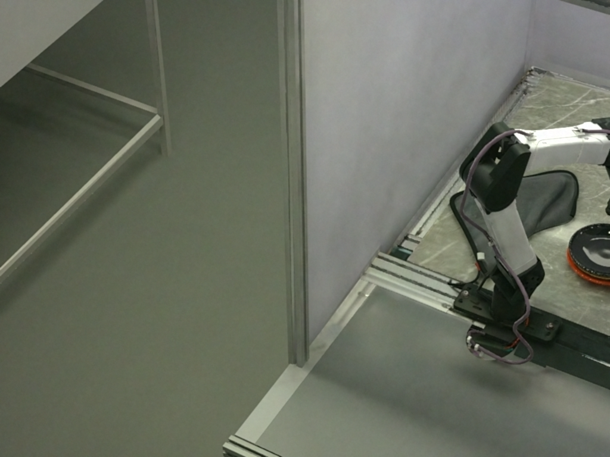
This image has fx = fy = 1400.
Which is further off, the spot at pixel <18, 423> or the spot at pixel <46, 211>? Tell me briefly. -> The spot at pixel <46, 211>.
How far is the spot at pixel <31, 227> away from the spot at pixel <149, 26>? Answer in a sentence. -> It comes to 0.66 m.
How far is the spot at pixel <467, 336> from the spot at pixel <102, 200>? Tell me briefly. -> roughly 1.73 m
